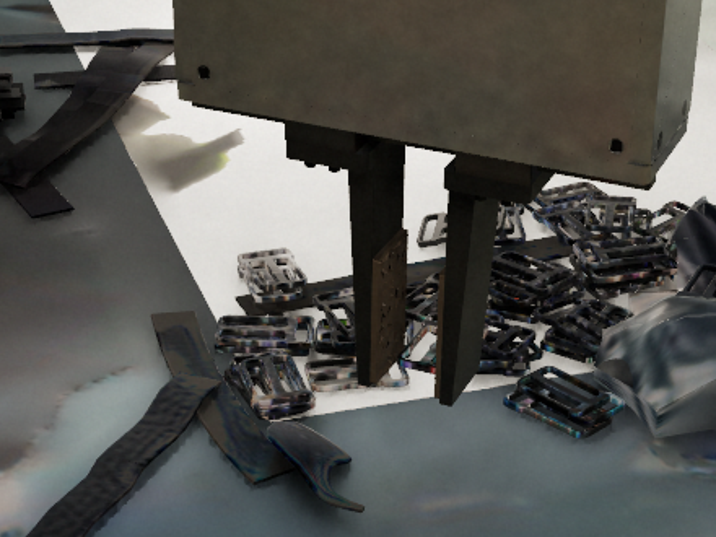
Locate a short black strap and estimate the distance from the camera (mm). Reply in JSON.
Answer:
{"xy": [197, 358], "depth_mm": 700}

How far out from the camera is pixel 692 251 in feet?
2.441

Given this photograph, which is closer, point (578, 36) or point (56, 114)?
point (578, 36)

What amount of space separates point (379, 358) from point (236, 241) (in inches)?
7.05

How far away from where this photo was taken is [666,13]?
1.719 feet

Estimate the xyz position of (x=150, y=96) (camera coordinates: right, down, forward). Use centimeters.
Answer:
(-9.7, -8.0, 91.9)

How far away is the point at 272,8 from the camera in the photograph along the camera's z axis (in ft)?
1.869

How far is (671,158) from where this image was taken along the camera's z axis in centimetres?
86.4

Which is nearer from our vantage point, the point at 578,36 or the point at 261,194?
the point at 578,36

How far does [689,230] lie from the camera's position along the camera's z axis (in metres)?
0.746

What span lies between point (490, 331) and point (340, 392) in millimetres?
61

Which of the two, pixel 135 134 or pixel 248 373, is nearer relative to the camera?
pixel 248 373

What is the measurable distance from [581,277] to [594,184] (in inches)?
4.23

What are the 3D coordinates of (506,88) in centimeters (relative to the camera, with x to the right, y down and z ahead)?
(4.2, -5.0, 55.0)

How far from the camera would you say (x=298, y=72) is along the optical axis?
57.5 cm

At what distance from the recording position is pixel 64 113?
2.935 feet

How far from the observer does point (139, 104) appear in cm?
91.1

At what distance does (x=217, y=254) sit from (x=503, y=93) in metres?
0.249
